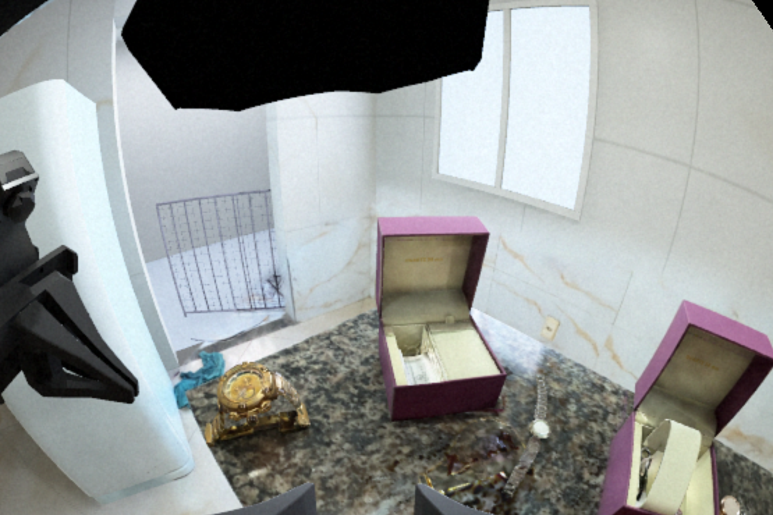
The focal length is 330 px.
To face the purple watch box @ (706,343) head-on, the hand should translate 11.8 inches to the right and 1.0 inches up.
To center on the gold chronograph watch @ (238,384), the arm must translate left.
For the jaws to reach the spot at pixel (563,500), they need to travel 6.5 inches to the right, 4.3 inches down and 4.5 inches forward.
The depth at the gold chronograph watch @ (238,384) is 10.0 inches.
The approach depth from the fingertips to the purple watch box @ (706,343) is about 3.3 inches.
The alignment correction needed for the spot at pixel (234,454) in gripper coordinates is 4.9 inches to the left and 3.0 inches down.
